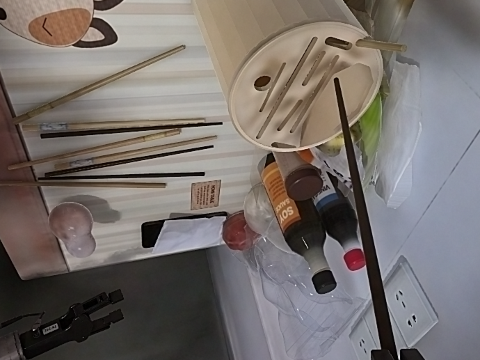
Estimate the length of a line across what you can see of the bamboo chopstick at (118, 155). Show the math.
True size: about 23.9 cm
Edge pixels: (54, 167), (217, 137)
Size in pixels = sqrt((217 - 54)^2 + (167 - 137)^2) = 166 px
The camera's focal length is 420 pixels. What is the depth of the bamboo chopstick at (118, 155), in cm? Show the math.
Distance = focal length * true size / size in pixels = 420 * 23.9 / 166 = 60.5 cm
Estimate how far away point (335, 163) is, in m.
0.555
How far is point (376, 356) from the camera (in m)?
0.171
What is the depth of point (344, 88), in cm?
46.4
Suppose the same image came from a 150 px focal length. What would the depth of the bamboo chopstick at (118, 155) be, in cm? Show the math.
Distance = focal length * true size / size in pixels = 150 * 23.9 / 166 = 21.6 cm
